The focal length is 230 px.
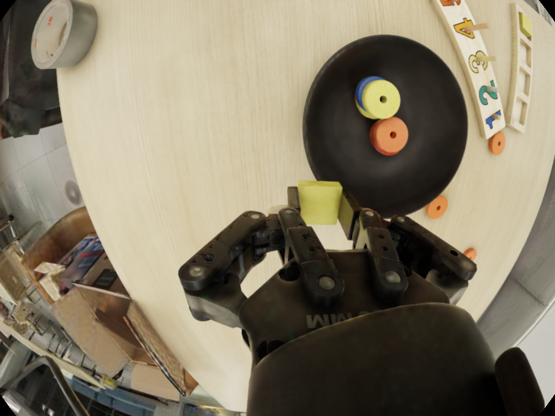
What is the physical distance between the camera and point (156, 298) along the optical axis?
36.7cm

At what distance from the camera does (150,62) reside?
0.632 ft

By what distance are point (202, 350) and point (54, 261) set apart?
61.8 centimetres

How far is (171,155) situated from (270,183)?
0.122m

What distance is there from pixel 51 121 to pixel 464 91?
3.034ft

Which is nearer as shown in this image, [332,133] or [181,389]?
[332,133]

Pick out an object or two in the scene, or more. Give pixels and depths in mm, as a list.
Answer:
- slotted wooden tray (519, 119): 202 mm
- grey duct tape roll (66, 57): 146 mm
- cardboard box (94, 342): 419 mm
- wooden number board (475, 48): 160 mm
- orange disc (393, 142): 205 mm
- yellow disc (368, 101): 177 mm

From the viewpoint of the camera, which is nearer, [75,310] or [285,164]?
[285,164]

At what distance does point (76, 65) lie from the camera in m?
0.178

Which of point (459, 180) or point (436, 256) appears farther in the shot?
point (459, 180)

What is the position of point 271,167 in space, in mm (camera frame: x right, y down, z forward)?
(-6, -45, 255)

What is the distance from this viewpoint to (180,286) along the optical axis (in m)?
0.347

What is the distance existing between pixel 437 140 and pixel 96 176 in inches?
17.30

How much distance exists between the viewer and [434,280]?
3.33 inches

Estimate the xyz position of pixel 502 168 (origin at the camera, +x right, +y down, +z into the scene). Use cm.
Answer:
(36.9, -6.5, 24.6)

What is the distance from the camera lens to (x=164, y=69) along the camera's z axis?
0.651 ft

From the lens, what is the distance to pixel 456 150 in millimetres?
184

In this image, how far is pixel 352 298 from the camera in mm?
74
